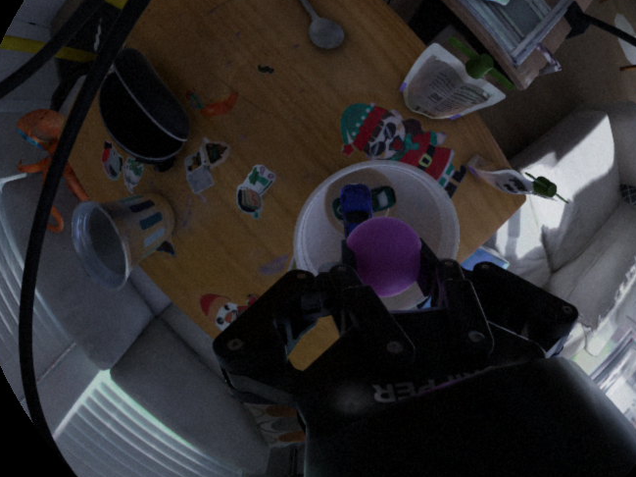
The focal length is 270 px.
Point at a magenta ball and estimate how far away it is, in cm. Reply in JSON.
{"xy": [386, 246], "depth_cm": 13.7}
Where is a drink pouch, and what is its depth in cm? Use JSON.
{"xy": [430, 86], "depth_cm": 22.4}
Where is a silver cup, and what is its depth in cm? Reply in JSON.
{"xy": [110, 257], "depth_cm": 22.1}
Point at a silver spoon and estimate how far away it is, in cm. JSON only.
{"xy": [331, 32], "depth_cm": 25.9}
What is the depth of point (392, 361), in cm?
6.1
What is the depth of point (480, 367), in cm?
6.1
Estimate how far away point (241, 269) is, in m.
0.322
